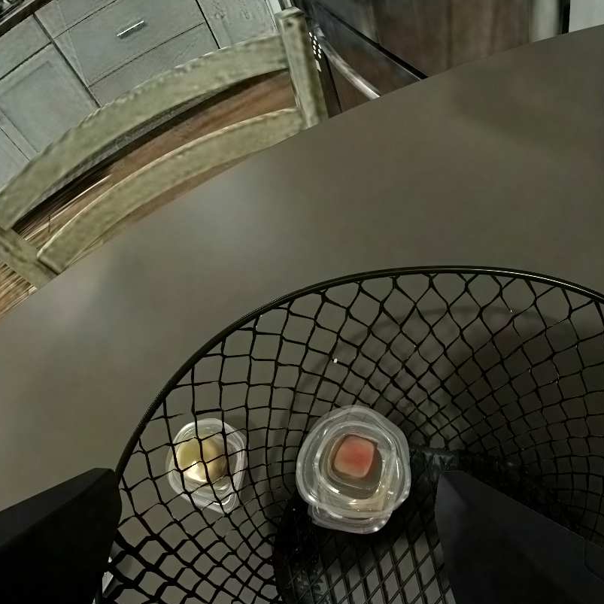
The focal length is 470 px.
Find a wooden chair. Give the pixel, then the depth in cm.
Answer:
(8, 201), 48.2 cm

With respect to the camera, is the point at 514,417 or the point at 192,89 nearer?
the point at 514,417

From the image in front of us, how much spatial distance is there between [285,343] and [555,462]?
0.160m

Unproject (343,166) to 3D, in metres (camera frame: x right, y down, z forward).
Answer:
(0.030, -0.101, 0.339)

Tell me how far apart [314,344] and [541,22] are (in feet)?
1.652

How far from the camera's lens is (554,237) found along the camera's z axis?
10.24 inches

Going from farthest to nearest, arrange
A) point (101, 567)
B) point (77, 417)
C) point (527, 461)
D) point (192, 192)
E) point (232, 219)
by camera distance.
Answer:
point (192, 192), point (232, 219), point (77, 417), point (527, 461), point (101, 567)

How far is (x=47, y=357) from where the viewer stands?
327mm

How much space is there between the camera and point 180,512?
233mm

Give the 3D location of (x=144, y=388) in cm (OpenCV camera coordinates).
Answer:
(-10.0, 5.3, 28.4)

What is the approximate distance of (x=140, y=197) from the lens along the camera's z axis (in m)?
0.564

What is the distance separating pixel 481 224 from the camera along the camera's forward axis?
0.279 metres

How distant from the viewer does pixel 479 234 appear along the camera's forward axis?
0.904 feet

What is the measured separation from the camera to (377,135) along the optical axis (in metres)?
0.350

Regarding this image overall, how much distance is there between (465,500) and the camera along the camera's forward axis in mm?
68

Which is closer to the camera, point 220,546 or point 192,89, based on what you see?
point 220,546

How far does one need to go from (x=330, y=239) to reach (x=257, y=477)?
0.155 m

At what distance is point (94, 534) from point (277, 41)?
51.5cm
